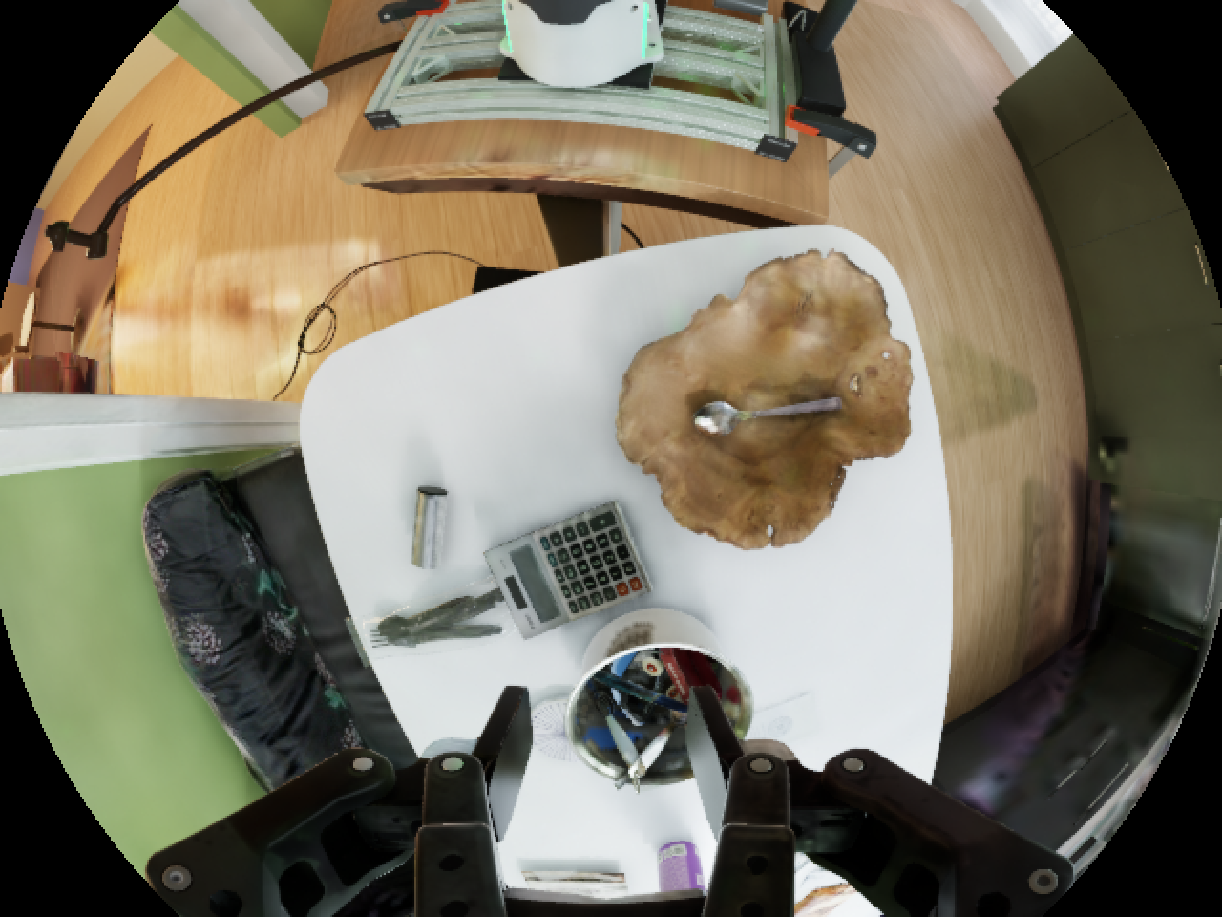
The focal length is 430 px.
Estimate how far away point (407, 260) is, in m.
1.133
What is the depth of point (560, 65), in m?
0.309
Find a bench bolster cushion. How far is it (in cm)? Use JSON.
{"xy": [283, 711], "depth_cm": 56.2}
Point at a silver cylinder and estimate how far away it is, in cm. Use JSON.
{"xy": [422, 533], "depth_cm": 40.2}
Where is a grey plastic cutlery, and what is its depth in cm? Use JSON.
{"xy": [451, 614], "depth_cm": 42.4}
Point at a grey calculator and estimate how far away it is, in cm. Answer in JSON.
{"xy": [560, 560], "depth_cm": 41.7}
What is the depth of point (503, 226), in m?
1.124
